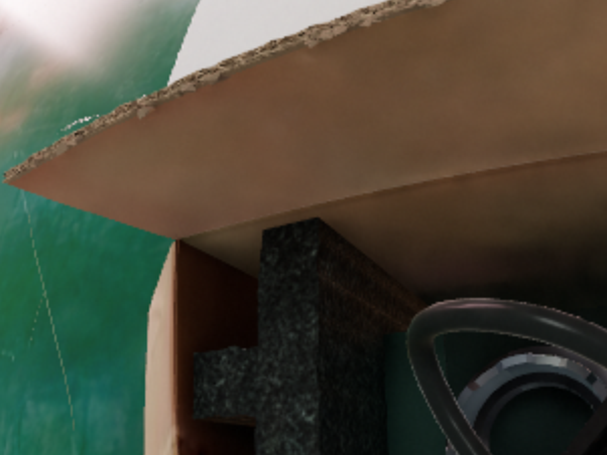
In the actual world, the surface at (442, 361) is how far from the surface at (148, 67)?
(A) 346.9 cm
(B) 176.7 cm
B
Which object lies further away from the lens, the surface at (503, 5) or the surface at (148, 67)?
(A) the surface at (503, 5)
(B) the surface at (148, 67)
B
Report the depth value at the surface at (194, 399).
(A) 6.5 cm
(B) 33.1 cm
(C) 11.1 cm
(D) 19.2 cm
B
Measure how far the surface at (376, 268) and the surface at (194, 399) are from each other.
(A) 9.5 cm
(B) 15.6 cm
B
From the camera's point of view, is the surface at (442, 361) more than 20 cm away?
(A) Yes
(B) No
A
